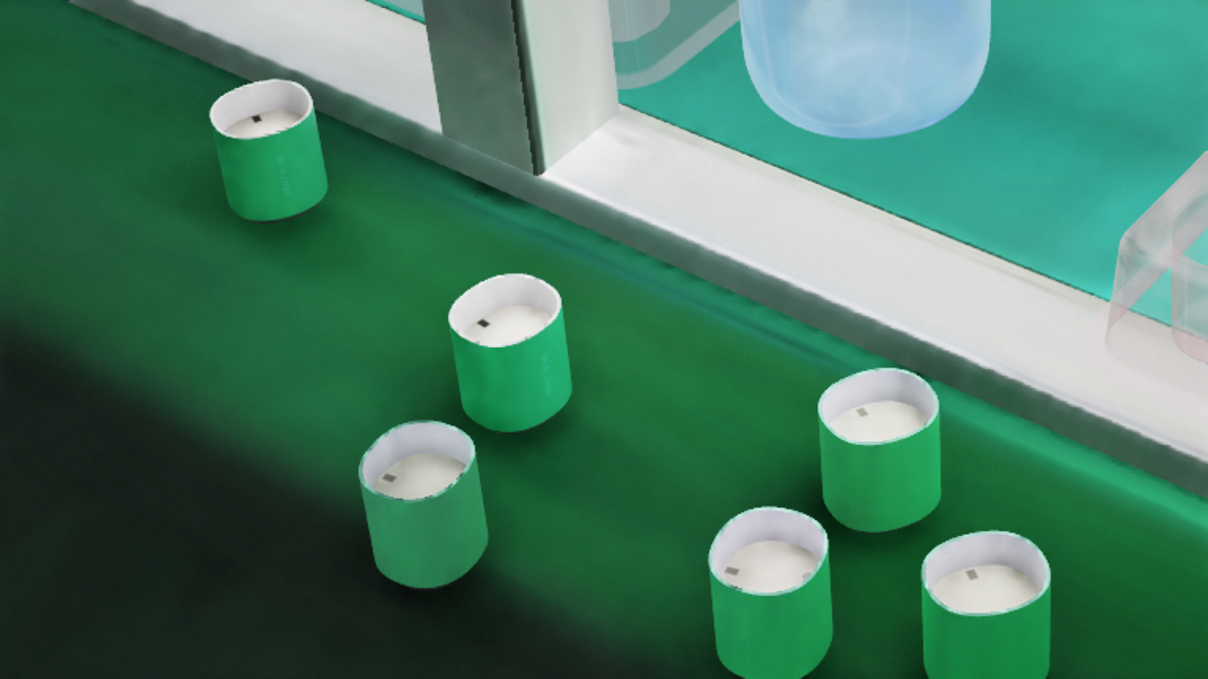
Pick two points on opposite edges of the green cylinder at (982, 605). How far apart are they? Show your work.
Actual span ~ 3.1 cm
Opposite edges: (921, 605), (1050, 605)
Apparent span = 1050 - 921 = 129 px
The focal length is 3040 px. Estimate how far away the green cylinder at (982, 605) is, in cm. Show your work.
Distance = focal length * actual span / apparent span = 3040 * 3.1 / 129 = 73.1 cm
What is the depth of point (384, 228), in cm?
92.1
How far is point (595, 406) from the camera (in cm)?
85.1
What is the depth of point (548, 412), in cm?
84.0
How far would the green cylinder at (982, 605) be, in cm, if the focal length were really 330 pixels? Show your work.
Distance = focal length * actual span / apparent span = 330 * 3.1 / 129 = 7.9 cm
